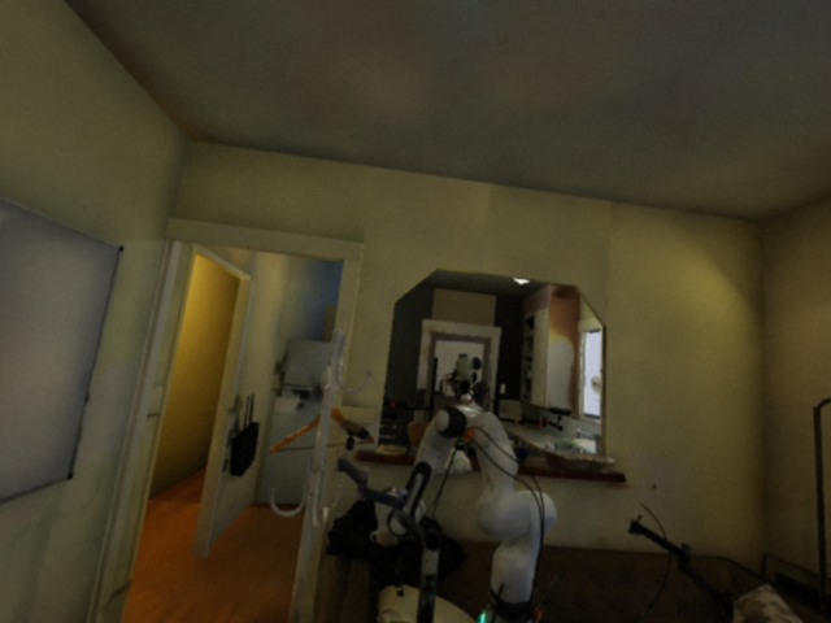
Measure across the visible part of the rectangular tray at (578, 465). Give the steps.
True span ≈ 33.5 cm
Edge pixels: (543, 453), (611, 467)
Span in pixels = √((611 - 543)² + (467 - 453)²) = 69 px
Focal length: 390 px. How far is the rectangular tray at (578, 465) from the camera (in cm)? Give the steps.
Depth = focal length × true span / span in pixels = 390 × 33.5 / 69 = 189.3 cm
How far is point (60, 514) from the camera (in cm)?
149.5
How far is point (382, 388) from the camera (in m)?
1.974
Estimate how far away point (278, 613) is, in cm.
226.2
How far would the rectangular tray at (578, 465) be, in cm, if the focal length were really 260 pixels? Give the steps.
Depth = focal length × true span / span in pixels = 260 × 33.5 / 69 = 126.2 cm
